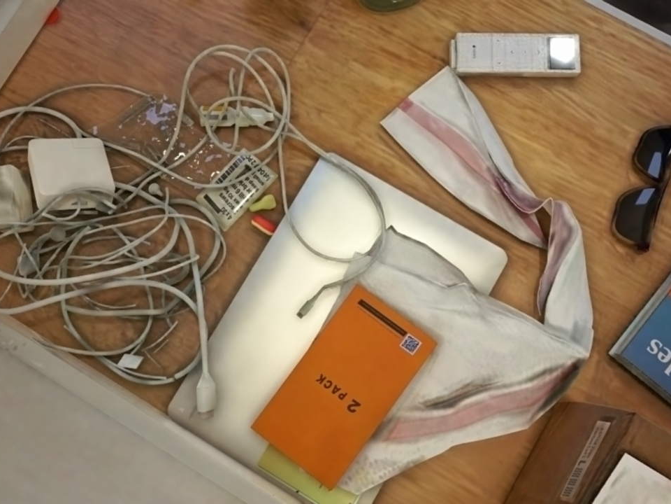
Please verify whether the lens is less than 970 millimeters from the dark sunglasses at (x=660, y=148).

Yes

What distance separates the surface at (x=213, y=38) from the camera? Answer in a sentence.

The surface at (x=213, y=38) appears at a camera distance of 748 millimeters.

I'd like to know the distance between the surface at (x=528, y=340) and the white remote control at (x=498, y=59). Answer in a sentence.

The 3D distance between the surface at (x=528, y=340) and the white remote control at (x=498, y=59) comes to 294 millimeters.

